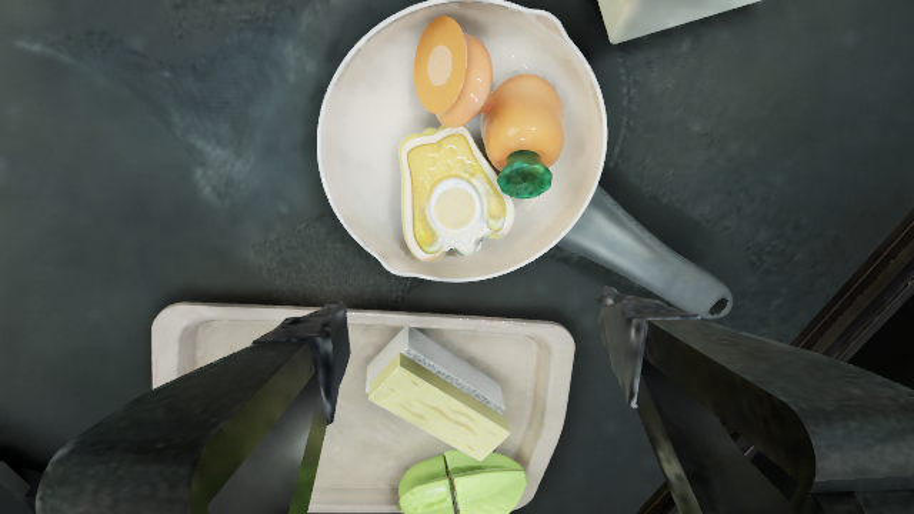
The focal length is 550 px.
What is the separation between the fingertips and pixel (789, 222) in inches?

Approx. 8.6 inches.

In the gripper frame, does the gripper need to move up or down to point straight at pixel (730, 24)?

Up.

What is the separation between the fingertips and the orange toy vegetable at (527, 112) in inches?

Approx. 4.0 inches.

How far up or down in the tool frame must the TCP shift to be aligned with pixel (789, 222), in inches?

Down: 1.6 inches.

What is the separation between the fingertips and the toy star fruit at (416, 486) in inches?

Approx. 7.9 inches.

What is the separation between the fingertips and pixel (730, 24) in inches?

Approx. 7.2 inches.

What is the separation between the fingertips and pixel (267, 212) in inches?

Approx. 5.7 inches.

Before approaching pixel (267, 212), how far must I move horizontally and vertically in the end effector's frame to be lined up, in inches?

Left: 3.5 inches, down: 0.9 inches.

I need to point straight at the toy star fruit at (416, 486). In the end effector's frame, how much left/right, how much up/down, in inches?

Left: 1.0 inches, down: 7.1 inches.

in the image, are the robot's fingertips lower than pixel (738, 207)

Yes.

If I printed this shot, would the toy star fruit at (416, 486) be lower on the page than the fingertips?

Yes.

